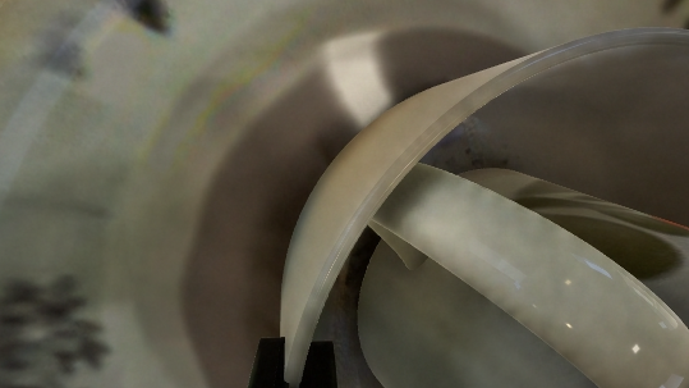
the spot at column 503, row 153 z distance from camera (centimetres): 16.9
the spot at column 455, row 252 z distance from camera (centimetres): 8.4
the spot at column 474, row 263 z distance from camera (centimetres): 8.1
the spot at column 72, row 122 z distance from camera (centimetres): 12.3
